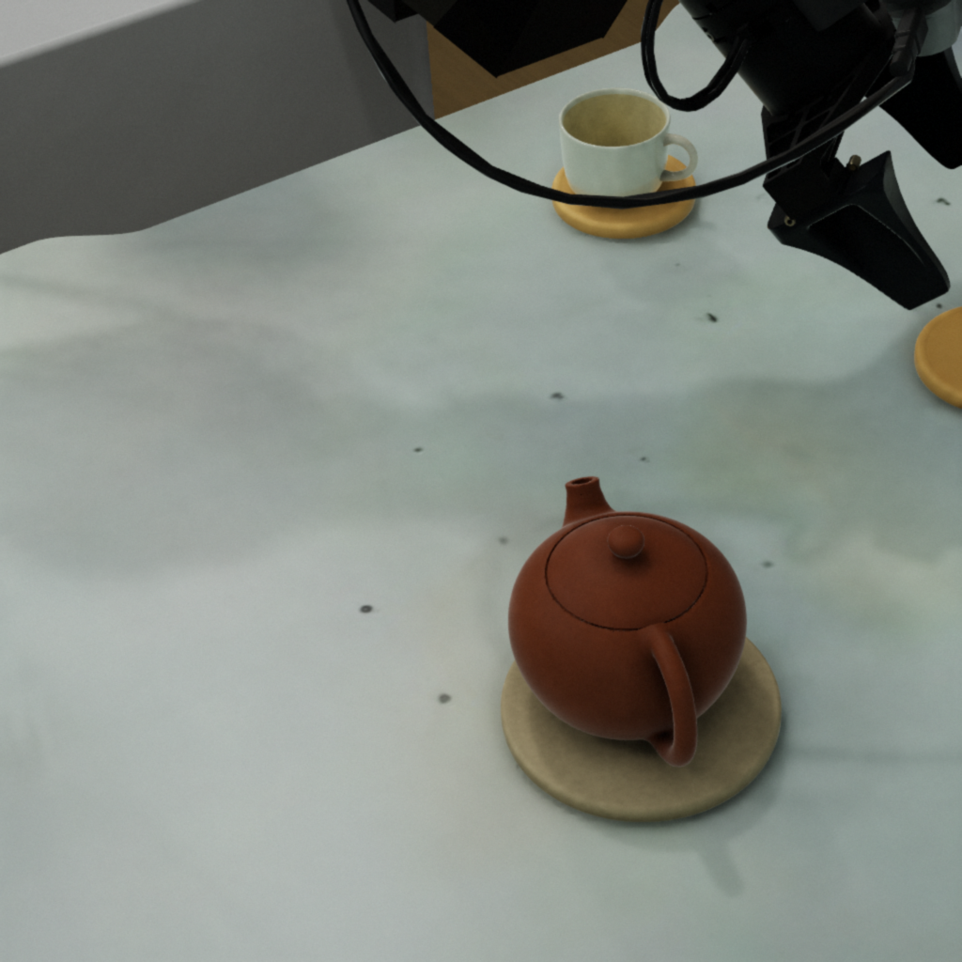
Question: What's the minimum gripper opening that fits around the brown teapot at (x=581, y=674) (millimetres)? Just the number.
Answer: 86

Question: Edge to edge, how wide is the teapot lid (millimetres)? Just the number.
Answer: 57

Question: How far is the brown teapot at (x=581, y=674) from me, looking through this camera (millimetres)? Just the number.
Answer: 682

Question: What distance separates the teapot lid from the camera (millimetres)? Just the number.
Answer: 690

